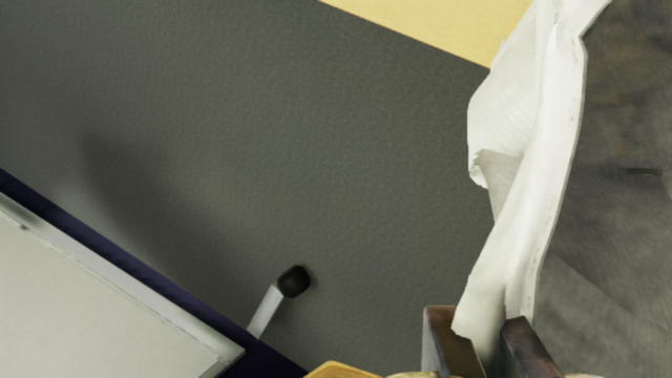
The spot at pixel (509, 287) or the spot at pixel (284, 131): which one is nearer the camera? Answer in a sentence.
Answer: I'd say the spot at pixel (509, 287).
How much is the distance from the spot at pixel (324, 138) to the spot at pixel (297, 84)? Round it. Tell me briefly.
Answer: 14 cm
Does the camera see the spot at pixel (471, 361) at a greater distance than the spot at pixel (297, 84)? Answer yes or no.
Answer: No.
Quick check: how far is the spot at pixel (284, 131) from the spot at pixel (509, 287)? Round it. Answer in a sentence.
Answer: They're about 178 cm apart.
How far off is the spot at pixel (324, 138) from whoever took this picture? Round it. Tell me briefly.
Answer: Roughly 185 cm from the viewpoint.
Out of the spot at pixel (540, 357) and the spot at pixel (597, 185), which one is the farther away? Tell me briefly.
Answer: the spot at pixel (597, 185)
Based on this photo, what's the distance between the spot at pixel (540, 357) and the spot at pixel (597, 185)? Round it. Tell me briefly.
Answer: approx 20 cm
